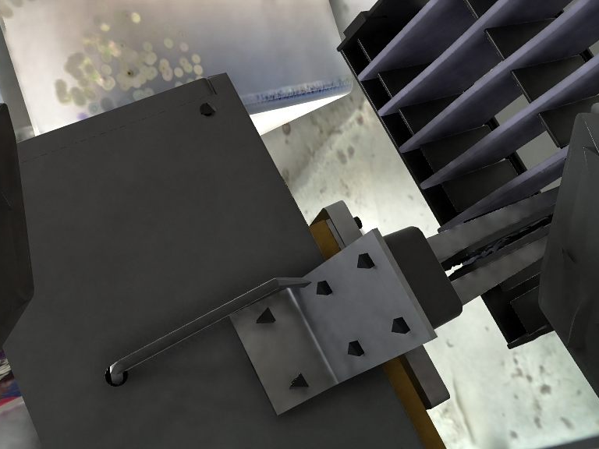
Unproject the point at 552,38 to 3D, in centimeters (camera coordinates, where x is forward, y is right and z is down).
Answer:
(21.3, 7.6, -5.6)

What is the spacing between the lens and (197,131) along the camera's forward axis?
189 millimetres

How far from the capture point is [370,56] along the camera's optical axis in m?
0.27

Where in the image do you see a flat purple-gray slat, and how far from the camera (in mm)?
(539, 181), 247 mm

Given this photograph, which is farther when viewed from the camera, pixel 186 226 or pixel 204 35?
pixel 204 35

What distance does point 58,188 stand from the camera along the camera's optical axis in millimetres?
175

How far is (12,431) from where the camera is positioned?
161 millimetres

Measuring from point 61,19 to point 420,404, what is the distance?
183 mm

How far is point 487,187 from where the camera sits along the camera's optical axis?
267mm

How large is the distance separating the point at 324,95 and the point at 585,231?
0.26 metres

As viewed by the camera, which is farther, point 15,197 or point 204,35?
point 204,35

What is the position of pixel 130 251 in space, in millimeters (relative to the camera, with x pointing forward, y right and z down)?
(174, -43, 7)

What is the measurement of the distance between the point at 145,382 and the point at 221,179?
0.06 metres

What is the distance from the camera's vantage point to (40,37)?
24.4 cm

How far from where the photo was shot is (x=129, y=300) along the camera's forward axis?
0.17m

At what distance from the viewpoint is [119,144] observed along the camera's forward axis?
0.18 metres
